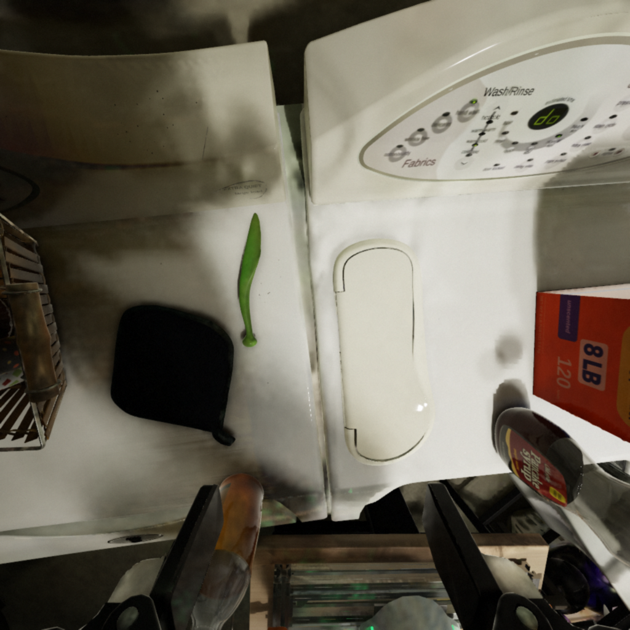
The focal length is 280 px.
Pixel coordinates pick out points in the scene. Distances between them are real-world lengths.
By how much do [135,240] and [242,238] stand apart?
0.456 ft

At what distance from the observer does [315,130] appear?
10.77 inches

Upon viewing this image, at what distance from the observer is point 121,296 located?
372 mm

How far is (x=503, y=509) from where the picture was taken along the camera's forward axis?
3.940 ft

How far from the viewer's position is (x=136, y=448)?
16.05 inches

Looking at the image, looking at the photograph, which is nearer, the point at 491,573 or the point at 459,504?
the point at 491,573

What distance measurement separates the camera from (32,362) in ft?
0.77

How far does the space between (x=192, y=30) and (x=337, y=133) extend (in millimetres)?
475

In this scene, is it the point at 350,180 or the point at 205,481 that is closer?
the point at 350,180

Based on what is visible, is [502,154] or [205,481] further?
[205,481]

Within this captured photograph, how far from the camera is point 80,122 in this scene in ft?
0.88

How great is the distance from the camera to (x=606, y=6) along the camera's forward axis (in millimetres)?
202

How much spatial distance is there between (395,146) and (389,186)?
0.182ft

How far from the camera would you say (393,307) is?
37.3cm

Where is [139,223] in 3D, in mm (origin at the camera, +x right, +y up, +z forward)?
(-225, 118, 356)

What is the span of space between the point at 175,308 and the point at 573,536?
1.24 m

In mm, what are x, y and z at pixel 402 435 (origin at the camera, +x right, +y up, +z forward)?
(127, -174, 400)
